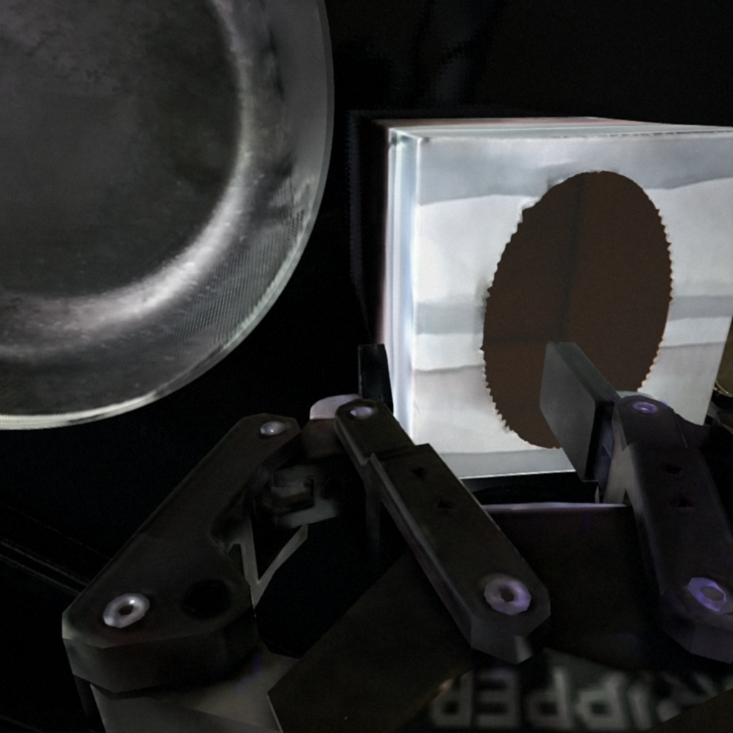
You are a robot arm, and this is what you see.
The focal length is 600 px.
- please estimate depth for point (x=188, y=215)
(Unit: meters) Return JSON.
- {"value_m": 0.28}
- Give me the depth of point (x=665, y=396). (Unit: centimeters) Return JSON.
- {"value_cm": 21}
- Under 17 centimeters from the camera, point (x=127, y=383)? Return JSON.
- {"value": false}
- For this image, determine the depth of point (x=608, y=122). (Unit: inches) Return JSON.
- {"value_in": 10}
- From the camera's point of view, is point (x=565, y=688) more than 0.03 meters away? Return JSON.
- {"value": true}
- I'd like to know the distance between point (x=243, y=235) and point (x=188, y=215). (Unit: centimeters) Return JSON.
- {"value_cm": 3}
